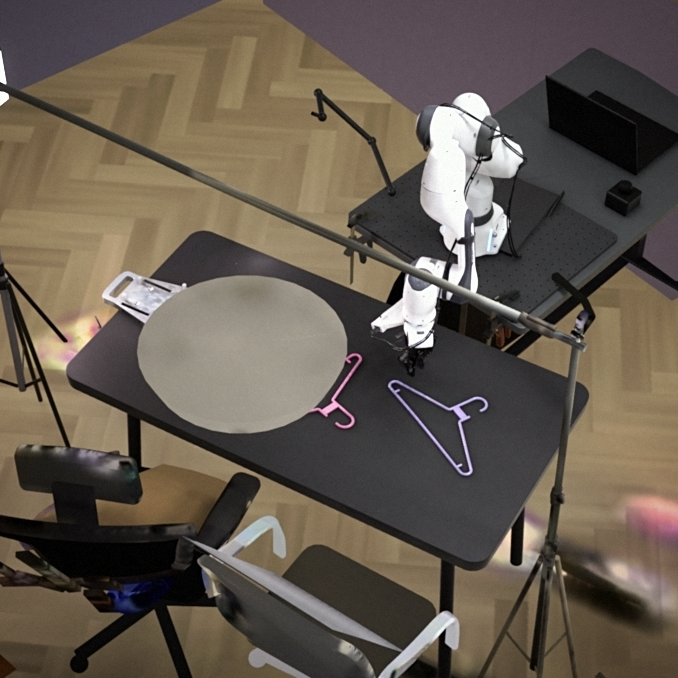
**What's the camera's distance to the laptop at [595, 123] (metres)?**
From the look of it, the laptop at [595, 123] is 4.99 m from the camera.

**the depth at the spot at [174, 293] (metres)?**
The spot at [174, 293] has a depth from the camera of 4.73 m.

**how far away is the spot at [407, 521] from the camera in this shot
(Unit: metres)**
The spot at [407, 521] has a depth from the camera of 4.20 m.

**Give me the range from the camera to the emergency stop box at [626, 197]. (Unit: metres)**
The emergency stop box at [626, 197] appears at a camera distance of 4.88 m.

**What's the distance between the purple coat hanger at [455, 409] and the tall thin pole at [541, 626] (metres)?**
A string stretched from the purple coat hanger at [455, 409] to the tall thin pole at [541, 626] would measure 0.62 m.

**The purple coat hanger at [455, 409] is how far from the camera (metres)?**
From the lens, the purple coat hanger at [455, 409] is about 4.46 m away.

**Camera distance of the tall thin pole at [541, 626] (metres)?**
The tall thin pole at [541, 626] has a depth from the camera of 4.34 m.

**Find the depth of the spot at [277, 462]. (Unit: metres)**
The camera depth at the spot at [277, 462] is 4.33 m.

